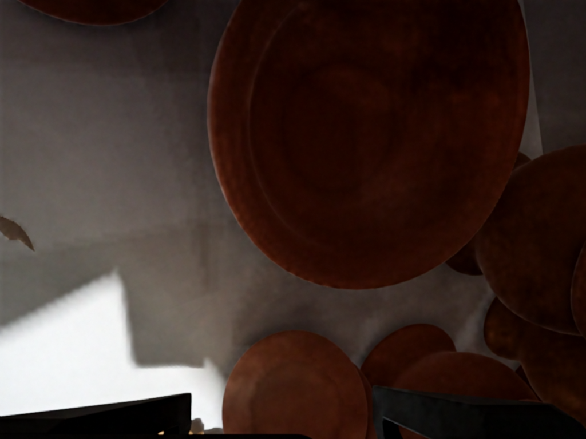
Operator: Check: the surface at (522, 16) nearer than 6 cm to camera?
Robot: No.
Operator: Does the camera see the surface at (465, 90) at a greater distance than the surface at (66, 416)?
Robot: Yes.
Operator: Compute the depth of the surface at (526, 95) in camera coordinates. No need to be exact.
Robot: Approximately 11 cm.
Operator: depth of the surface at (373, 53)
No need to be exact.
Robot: The surface at (373, 53) sits about 12 cm away.
